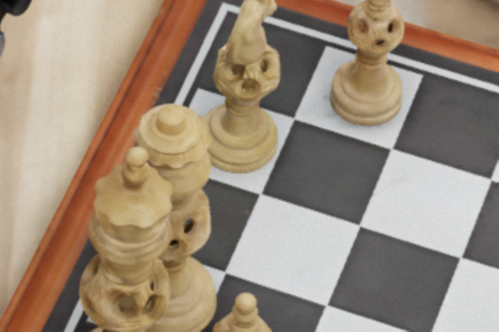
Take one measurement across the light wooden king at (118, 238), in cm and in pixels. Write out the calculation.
Real size ≈ 2.7 cm
Opposite edges: (89, 238), (170, 240)
Size in the image = sqrt((170 - 89)^2 + (240 - 238)^2) = 81 px
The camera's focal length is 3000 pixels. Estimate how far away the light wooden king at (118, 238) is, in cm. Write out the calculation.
Distance = focal length * real size / size in the image = 3000 * 2.7 / 81 = 100.0 cm
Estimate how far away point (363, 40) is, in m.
1.128
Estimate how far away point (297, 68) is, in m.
1.179
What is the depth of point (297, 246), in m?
1.122
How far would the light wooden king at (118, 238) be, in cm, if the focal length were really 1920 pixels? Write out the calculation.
Distance = focal length * real size / size in the image = 1920 * 2.7 / 81 = 64.0 cm
